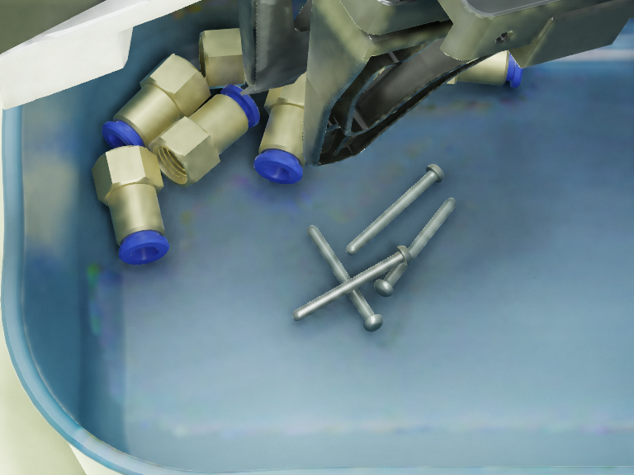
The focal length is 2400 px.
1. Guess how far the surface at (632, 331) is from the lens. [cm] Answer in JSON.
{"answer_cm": 58.9}
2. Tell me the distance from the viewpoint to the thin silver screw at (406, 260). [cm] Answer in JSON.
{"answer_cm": 58.9}
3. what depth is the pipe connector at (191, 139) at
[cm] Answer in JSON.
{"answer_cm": 59.8}
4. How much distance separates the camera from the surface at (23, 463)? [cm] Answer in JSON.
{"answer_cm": 57.2}
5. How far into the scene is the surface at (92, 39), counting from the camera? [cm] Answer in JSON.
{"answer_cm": 43.0}
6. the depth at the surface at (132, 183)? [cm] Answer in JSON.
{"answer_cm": 59.3}
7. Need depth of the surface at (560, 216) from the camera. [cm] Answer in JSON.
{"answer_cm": 60.5}
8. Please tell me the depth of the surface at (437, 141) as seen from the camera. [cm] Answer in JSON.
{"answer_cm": 61.6}
